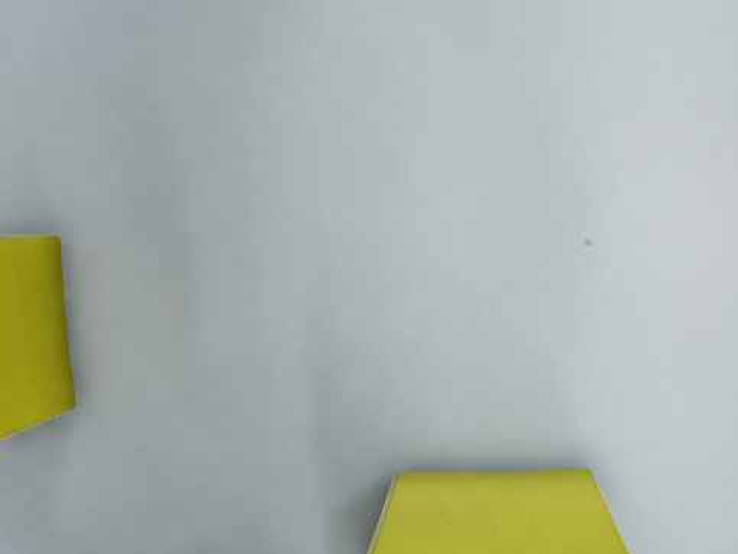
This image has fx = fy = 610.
Could you tell me how far apart point [356, 101] and point [214, 405] really are?
=> Approximately 85 mm.
Compute the depth of point [214, 405] in camera coordinates.
=> Depth: 154 mm.
Let me check the distance from point [691, 240] to point [320, 289].
=> It's about 92 mm.
